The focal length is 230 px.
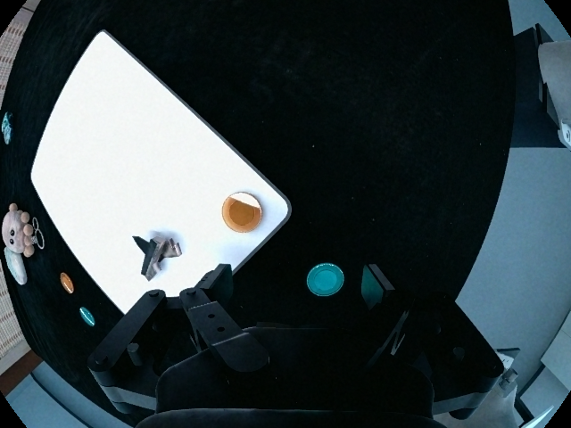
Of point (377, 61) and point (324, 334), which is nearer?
point (324, 334)

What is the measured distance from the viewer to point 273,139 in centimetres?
16.7

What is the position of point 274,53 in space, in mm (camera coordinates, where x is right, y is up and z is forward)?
(-9, 128, 153)

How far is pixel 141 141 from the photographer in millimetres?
168

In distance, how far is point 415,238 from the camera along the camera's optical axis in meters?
0.177

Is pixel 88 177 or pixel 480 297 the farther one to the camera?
pixel 480 297

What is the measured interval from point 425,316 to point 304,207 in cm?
11.6

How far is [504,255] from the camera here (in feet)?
2.996

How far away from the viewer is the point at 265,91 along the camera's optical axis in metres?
0.160

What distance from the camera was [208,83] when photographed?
0.524 feet

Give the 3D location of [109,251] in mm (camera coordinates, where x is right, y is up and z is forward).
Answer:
(-185, -39, 192)

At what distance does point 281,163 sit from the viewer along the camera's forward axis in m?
0.171

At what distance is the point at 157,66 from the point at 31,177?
0.853 ft

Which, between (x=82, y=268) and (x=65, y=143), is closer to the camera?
(x=65, y=143)

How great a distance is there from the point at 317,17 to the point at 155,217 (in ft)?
0.729

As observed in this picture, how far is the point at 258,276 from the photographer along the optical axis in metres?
0.190

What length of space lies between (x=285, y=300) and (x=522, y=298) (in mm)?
1977
